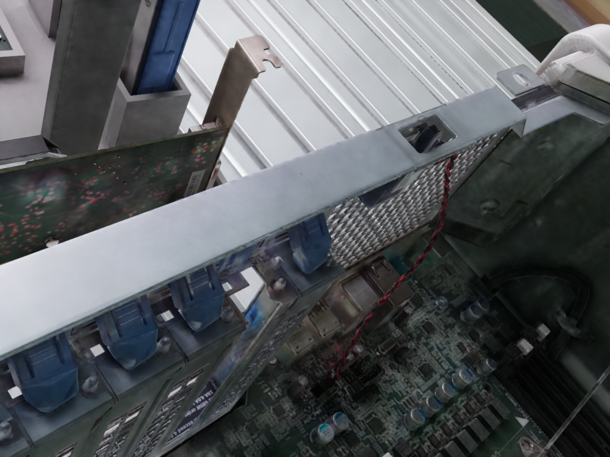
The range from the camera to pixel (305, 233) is 0.19 m.
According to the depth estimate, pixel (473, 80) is 0.58 m from the camera.
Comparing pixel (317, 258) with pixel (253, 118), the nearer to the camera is pixel (317, 258).
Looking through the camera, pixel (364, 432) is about 0.30 m away.
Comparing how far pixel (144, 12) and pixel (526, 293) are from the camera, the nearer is pixel (144, 12).
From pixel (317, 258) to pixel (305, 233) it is 0.01 m.
